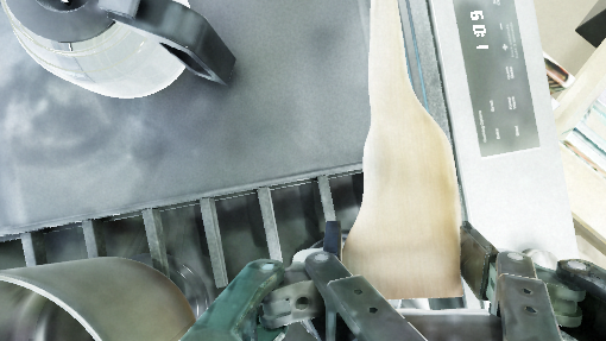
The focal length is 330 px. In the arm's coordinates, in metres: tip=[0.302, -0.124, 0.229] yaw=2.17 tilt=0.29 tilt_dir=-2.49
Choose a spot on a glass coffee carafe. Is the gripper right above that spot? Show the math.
Glass coffee carafe: at (108, 6)
Where the gripper would land: (365, 211)
Error right in the picture ≈ -0.186 m
Error up in the picture ≈ 0.151 m
Picture right, in the arm's axes = (cos(yaw), sin(yaw)) = (cos(2.17), sin(2.17)) = (-0.564, 0.826)
Picture up, in the arm's axes = (-sin(yaw), cos(yaw)) = (-0.826, -0.564)
Move = error right × picture right + error up × picture up = -0.186 × (-0.564, 0.826) + 0.151 × (-0.826, -0.564) = (-0.020, -0.239) m
Target = tip + move = (0.302, -0.124) + (-0.020, -0.239) = (0.282, -0.363) m
Length of the move = √((-0.020)² + (-0.239)²) = 0.240 m
Lined up (within 0.02 m)? 0.240 ≥ 0.02, so no
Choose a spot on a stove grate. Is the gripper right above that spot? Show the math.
Stove grate: at (94, 237)
Where the gripper would land: (365, 211)
Error right in the picture ≈ -0.269 m
Error up in the picture ≈ -0.020 m
Picture right, in the arm's axes = (cos(yaw), sin(yaw)) = (cos(2.17), sin(2.17)) = (-0.564, 0.826)
Picture up, in the arm's axes = (-sin(yaw), cos(yaw)) = (-0.826, -0.564)
Move = error right × picture right + error up × picture up = -0.269 × (-0.564, 0.826) + (-0.020) × (-0.826, -0.564) = (0.168, -0.211) m
Target = tip + move = (0.302, -0.124) + (0.168, -0.211) = (0.470, -0.335) m
Length of the move = √(0.168² + (-0.211)²) = 0.270 m
Lined up (within 0.02 m)? 0.270 ≥ 0.02, so no
